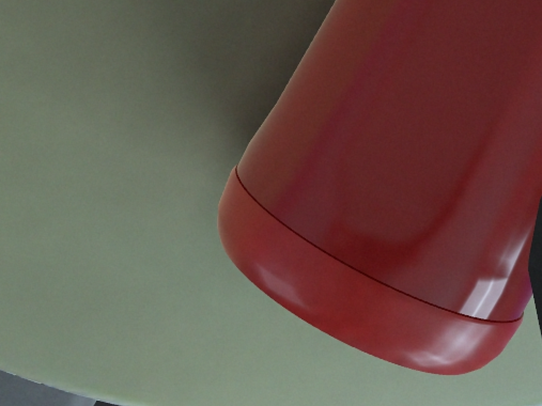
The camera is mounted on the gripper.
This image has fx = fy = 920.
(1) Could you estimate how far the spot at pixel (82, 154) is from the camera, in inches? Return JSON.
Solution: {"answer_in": 10.8}
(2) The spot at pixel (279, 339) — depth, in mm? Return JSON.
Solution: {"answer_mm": 320}
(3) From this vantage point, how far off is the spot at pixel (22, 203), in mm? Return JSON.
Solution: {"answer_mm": 278}
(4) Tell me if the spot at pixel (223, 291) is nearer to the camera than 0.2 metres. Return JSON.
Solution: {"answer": false}
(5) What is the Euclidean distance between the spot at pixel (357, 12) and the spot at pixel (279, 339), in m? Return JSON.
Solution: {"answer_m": 0.140}
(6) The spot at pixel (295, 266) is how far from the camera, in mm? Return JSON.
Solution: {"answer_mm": 215}
